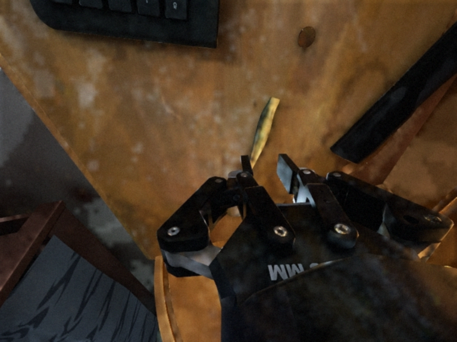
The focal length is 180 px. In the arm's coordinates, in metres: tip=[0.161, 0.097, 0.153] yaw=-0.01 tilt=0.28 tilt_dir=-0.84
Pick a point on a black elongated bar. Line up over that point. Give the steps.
Black elongated bar: pixel (422, 84)
Where the gripper would land: (240, 128)
Gap right in the image ≈ 0.222 m
Gap up in the image ≈ 0.041 m
Image right, in the arm's axes = (cos(yaw), sin(yaw)) = (cos(-0.01), sin(-0.01)) = (1.000, -0.010)
Image up, in the arm's axes = (-sin(yaw), cos(yaw)) = (0.010, 1.000)
Move = gap right × image right + gap up × image up = 0.222 × (1.000, -0.010) + 0.041 × (0.010, 1.000) = (0.222, 0.039) m
Target = tip + move = (0.161, 0.097) + (0.222, 0.039) = (0.383, 0.136) m
Length of the move = √(0.222² + 0.039²) = 0.225 m
Lined up already (within 0.02 m)? 0.225 ≥ 0.02, so no
